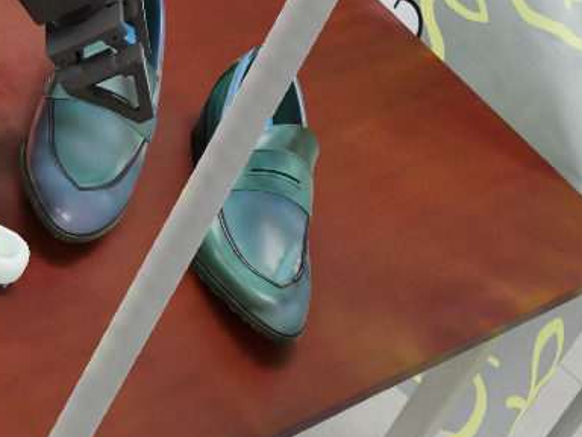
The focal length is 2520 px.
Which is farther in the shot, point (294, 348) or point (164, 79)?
point (164, 79)

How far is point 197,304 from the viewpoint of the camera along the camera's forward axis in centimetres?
209.1

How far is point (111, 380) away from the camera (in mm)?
1407

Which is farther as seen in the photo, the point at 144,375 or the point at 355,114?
the point at 355,114

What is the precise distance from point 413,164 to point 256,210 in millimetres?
289

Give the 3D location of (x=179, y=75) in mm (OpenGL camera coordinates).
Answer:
(-102, 131, -2314)

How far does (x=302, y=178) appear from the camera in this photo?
214.4 cm

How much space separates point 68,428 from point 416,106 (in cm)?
106.3

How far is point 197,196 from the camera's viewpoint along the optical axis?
1323 mm

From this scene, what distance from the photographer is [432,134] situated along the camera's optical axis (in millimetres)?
2420

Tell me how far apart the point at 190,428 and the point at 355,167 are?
430 millimetres

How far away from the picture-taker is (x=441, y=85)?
8.164 feet

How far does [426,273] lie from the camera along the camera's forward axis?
225.5 cm

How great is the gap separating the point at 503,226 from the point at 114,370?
100.5cm

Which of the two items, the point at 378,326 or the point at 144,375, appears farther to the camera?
the point at 378,326

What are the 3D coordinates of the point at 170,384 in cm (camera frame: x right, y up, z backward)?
(-9.6, -13.2, -200.6)

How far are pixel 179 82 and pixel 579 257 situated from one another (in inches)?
16.23

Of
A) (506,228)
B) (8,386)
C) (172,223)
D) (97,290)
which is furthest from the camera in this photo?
(506,228)

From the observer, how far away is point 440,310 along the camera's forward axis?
2226 millimetres

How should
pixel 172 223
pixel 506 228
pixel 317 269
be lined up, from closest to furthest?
pixel 172 223
pixel 317 269
pixel 506 228

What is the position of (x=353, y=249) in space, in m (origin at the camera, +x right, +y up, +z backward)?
(0.056, -0.028, -2.236)

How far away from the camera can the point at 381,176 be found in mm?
2333

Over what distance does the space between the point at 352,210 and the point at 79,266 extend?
0.317 meters
